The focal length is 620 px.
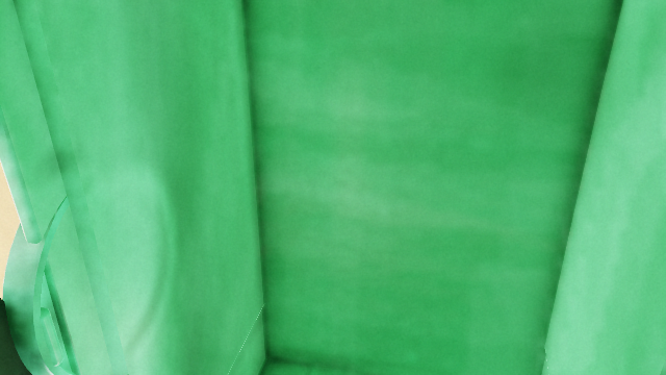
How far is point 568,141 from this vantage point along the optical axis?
0.111 meters

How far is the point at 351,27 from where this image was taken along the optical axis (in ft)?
0.358

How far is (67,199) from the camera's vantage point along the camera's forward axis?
0.073 metres

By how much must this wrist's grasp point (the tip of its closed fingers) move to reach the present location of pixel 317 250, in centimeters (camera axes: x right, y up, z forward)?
(-0.5, 0.1, 5.3)

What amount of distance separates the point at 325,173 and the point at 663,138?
66 mm

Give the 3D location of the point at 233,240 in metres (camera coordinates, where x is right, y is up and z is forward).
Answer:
(-0.019, -0.010, 0.121)

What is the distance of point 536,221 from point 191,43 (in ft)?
0.237

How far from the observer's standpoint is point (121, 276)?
0.274 ft

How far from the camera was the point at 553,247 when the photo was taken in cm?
12.2

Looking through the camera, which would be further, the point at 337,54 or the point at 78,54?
the point at 337,54

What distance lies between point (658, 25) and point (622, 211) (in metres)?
0.025

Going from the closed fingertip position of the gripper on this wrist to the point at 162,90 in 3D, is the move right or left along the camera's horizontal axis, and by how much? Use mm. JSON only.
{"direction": "left", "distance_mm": 26}

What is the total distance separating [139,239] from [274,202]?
4.7 cm

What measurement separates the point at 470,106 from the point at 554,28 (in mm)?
19

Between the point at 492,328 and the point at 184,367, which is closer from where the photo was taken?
the point at 184,367

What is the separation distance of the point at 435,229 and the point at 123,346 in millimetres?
65

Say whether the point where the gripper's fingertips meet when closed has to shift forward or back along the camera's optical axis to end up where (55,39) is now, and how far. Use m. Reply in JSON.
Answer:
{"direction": "back", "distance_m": 0.017}

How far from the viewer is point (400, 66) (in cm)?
11.1

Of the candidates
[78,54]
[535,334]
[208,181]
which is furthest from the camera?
[535,334]

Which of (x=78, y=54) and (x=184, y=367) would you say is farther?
(x=184, y=367)

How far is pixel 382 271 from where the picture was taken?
5.29 inches

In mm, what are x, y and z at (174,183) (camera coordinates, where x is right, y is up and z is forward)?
(-24, 1, 94)

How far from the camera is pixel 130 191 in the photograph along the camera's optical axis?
0.083 metres

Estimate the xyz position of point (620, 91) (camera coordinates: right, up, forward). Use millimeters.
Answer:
(43, 14, 93)

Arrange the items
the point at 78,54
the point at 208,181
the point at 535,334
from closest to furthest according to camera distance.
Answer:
1. the point at 78,54
2. the point at 208,181
3. the point at 535,334

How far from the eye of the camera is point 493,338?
13.7cm

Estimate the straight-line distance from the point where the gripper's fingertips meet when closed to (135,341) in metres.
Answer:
0.032
